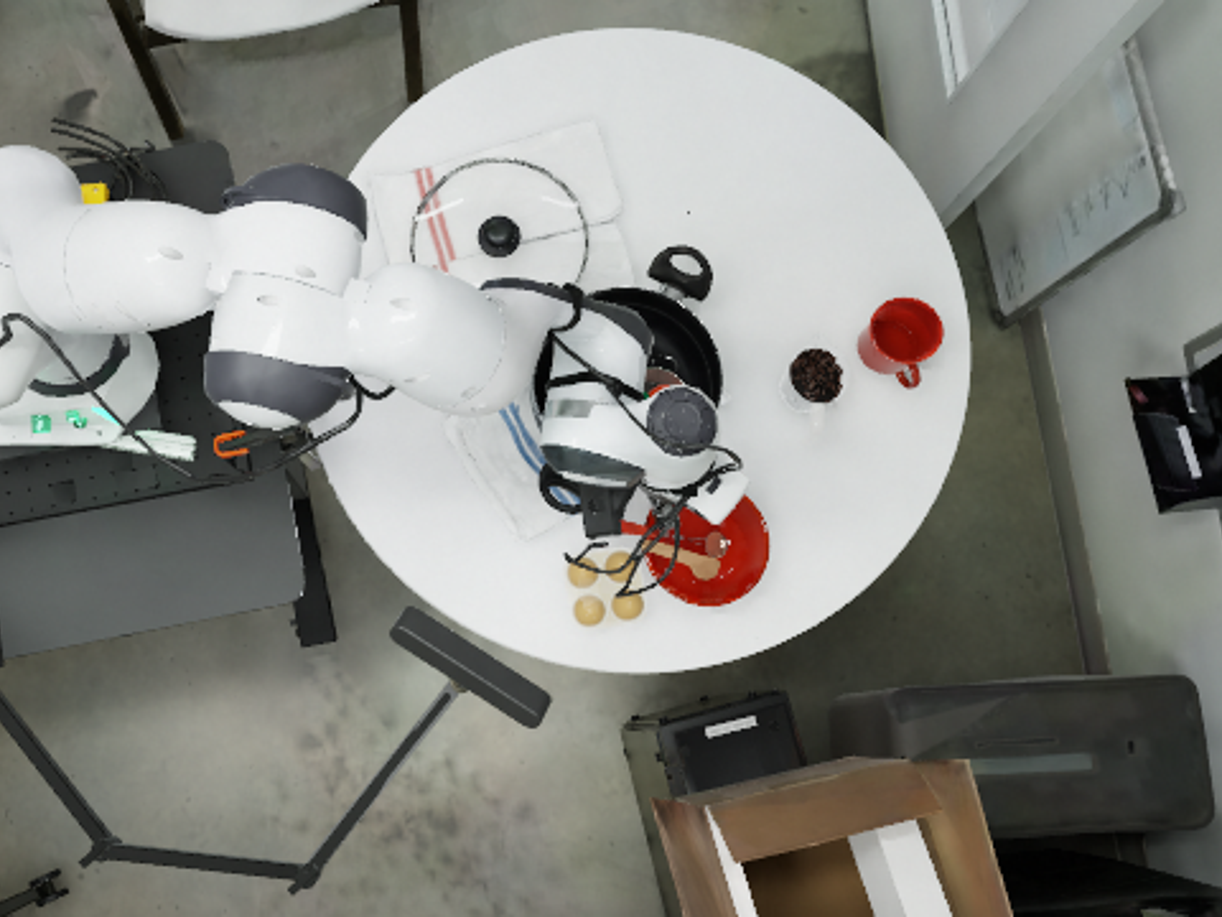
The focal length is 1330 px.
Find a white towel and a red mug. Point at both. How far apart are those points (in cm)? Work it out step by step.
White towel: pixel (571, 156), depth ≈ 184.4 cm
Red mug: pixel (910, 319), depth ≈ 176.0 cm
Offset in the image plane ≈ 49.9 cm
Depth offset = 184.4 - 176.0 = 8.4 cm
Distance = sqrt(offset in the image plane^2 + depth offset^2) = sqrt(49.9^2 + 8.4^2) = 50.6 cm
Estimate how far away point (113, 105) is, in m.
2.651
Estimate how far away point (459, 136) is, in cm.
186.5
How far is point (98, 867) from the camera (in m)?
2.361
